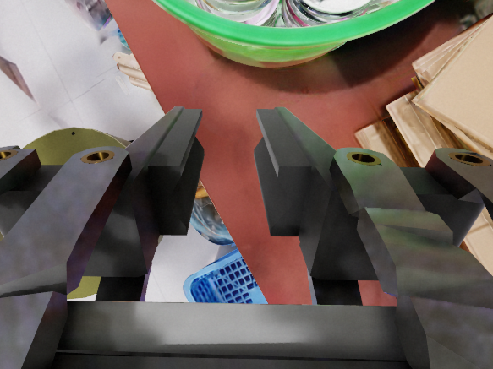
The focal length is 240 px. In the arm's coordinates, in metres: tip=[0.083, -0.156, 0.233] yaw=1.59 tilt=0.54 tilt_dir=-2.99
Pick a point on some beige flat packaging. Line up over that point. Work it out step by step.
Beige flat packaging: at (422, 61)
Going straight down, the gripper lands at: (241, 165)
Error right in the image ≈ 0.133 m
Error up in the image ≈ 0.066 m
Image right, in the arm's axes = (cos(yaw), sin(yaw)) = (cos(1.59), sin(1.59)) = (-0.019, 1.000)
Image up, in the arm's axes = (-sin(yaw), cos(yaw)) = (-1.000, -0.019)
Move = error right × image right + error up × image up = 0.133 × (-0.019, 1.000) + 0.066 × (-1.000, -0.019) = (-0.069, 0.132) m
Goal = tip + move = (0.083, -0.156) + (-0.069, 0.132) = (0.014, -0.024) m
Length of the move = √((-0.069)² + 0.132²) = 0.149 m
Lined up already (within 0.02 m)? 0.149 ≥ 0.02, so no
